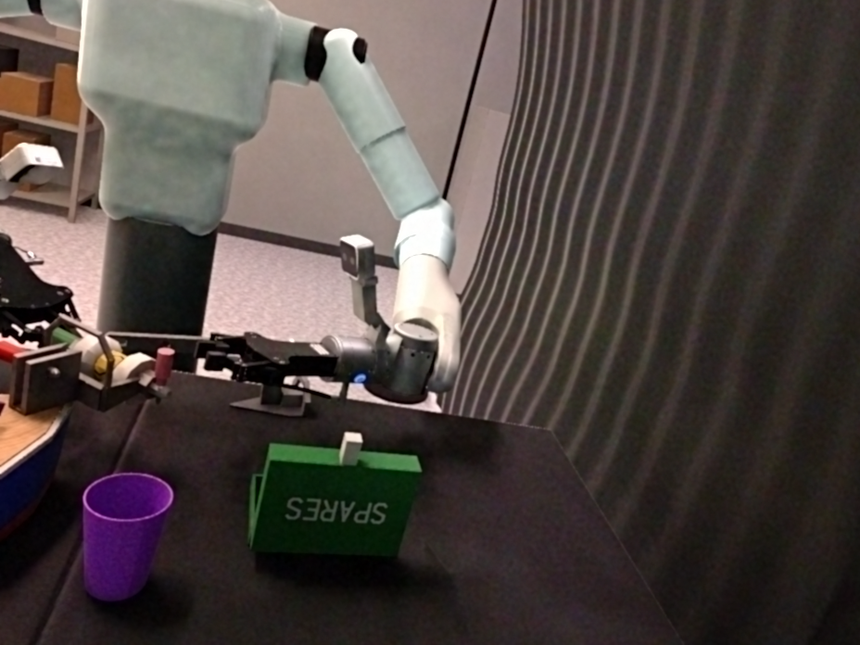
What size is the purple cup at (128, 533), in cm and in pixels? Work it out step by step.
True span ≈ 9.5 cm
Endpoints: (128, 473), (128, 597)
Span in pixels = 597 − 473 = 124 px
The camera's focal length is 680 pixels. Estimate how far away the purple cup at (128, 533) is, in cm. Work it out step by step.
Depth = focal length × true span ÷ span in pixels = 680 × 9.5 ÷ 124 = 52.1 cm
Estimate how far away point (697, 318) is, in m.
1.192
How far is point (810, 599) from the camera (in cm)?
84.0
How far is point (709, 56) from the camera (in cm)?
126.8
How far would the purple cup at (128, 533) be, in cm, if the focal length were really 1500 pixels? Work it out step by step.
Depth = focal length × true span ÷ span in pixels = 1500 × 9.5 ÷ 124 = 114.9 cm
